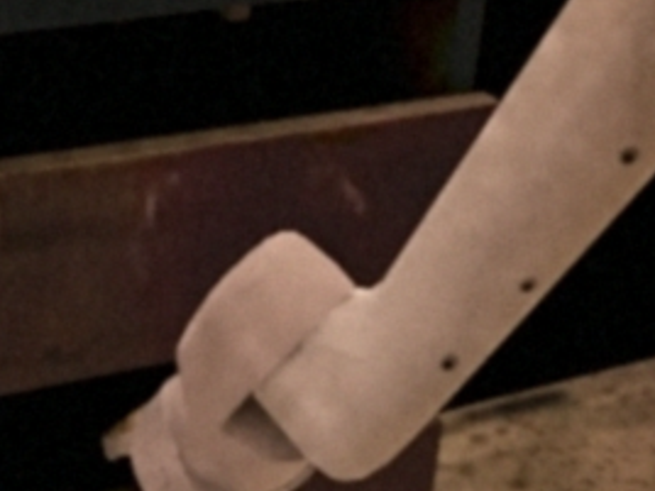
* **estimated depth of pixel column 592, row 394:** 92 inches.
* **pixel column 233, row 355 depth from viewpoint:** 34 inches.
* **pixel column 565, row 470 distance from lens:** 85 inches.
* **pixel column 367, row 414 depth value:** 34 inches.
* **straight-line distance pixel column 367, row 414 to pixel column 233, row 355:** 3 inches.
